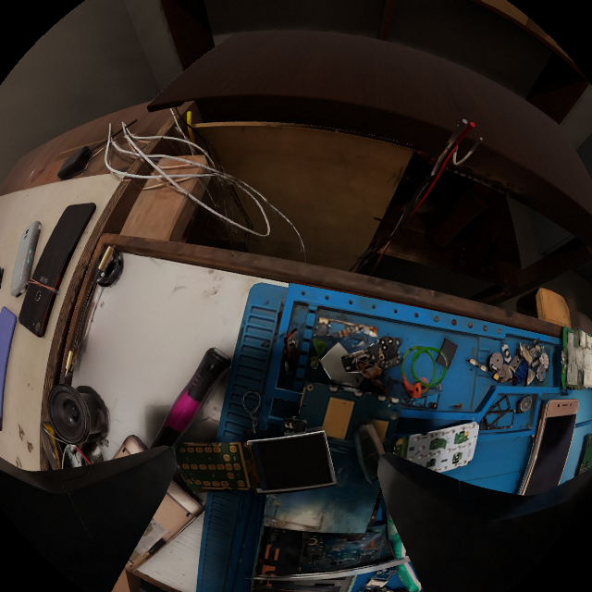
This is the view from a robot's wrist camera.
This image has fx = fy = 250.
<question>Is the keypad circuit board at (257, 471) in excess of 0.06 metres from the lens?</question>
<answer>Yes</answer>
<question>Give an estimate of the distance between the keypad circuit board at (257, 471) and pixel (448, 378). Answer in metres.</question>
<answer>Around 0.14 metres</answer>
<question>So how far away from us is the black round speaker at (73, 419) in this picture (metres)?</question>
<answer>Around 0.12 metres</answer>
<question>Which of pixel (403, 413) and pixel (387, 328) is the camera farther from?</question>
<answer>Pixel (387, 328)</answer>
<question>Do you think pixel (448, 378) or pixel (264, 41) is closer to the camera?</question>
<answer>Pixel (448, 378)</answer>
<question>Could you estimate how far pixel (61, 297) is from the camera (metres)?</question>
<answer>Around 0.18 metres</answer>
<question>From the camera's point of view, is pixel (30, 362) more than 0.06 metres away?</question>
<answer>Yes</answer>
